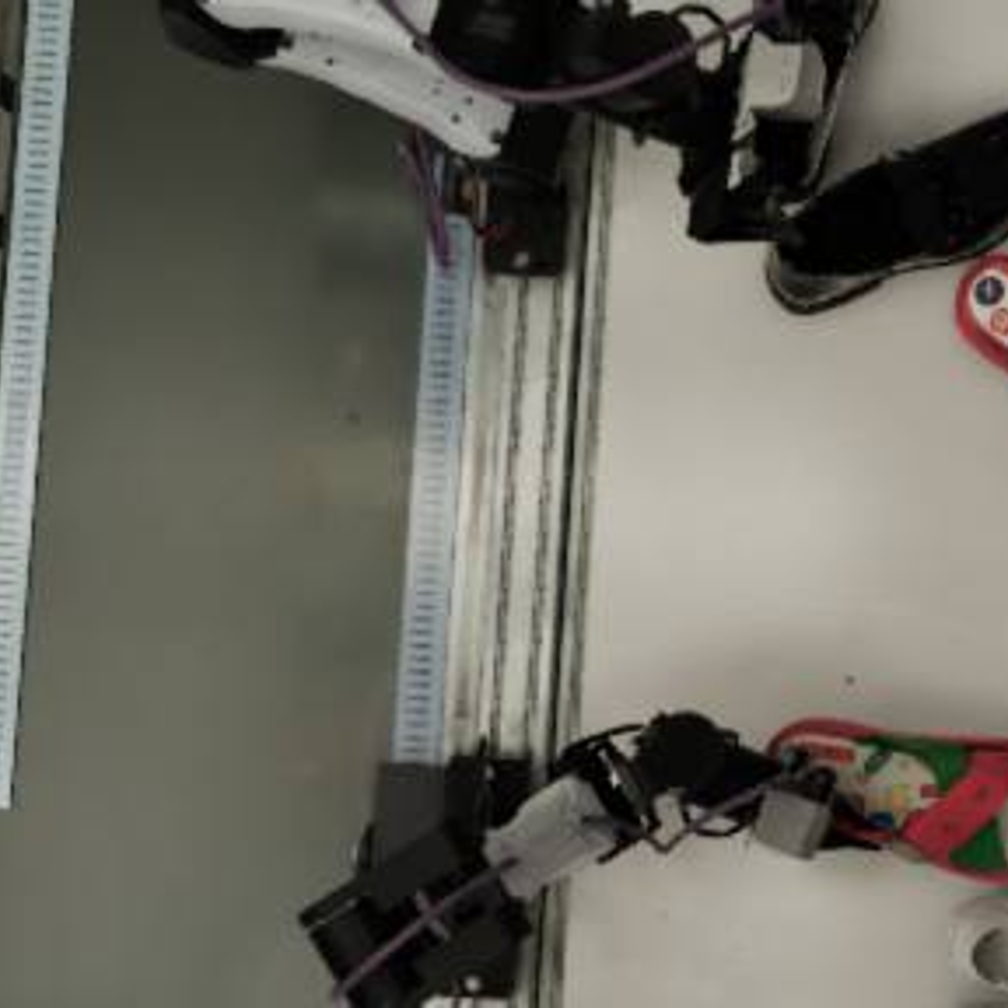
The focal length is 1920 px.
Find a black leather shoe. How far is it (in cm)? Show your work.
Position in the image: (957, 190)
Edges: (912, 147), (955, 261)
Apparent size = √((955 - 912)² + (261 - 147)²) = 122 px
Actual size ≈ 10.4 cm
Depth = focal length · actual size / apparent size = 1920 · 10.4 / 122 = 163.7 cm
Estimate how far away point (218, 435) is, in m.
1.680
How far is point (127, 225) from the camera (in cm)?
169.5
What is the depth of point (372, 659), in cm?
166.0
